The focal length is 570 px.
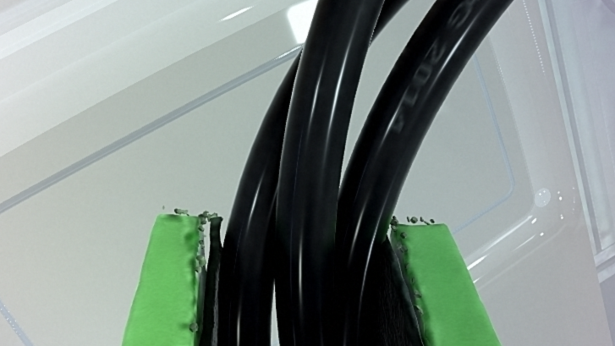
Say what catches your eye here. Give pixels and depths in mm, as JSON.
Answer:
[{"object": "black power cable", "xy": [342, 237], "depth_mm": 69}]

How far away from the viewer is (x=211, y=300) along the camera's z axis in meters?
0.059

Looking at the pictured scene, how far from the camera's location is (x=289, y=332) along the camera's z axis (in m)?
0.067

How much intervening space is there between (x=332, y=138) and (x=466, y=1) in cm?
2.1

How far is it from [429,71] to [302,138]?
1.6 cm

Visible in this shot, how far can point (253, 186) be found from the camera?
68 millimetres

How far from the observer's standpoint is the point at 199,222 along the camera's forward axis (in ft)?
0.233

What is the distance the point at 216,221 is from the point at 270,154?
0.44 inches

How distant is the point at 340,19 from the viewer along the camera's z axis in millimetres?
63

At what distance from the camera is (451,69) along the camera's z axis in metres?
0.066

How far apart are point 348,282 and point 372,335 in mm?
12

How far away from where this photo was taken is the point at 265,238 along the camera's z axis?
0.068 meters

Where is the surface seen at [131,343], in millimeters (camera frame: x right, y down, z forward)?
(-17, 17, 54)

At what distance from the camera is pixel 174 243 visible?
2.64 inches

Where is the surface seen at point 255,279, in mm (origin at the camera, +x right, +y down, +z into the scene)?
(-6, 13, 68)
